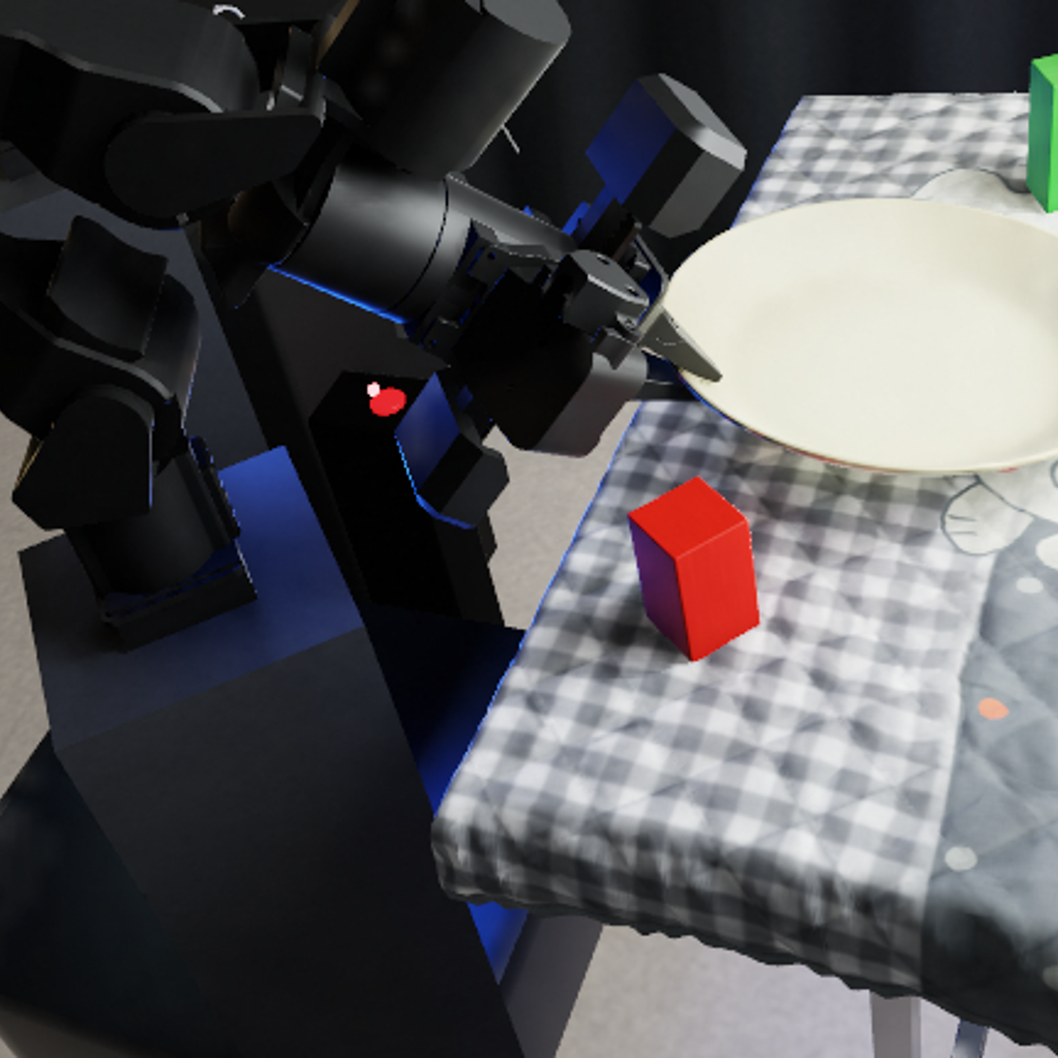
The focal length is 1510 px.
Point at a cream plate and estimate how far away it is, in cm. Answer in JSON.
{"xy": [836, 297], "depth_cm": 68.6}
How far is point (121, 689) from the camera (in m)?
0.646
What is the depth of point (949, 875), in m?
0.483
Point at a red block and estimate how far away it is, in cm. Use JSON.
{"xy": [691, 576], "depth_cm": 54.6}
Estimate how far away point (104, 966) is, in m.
1.176
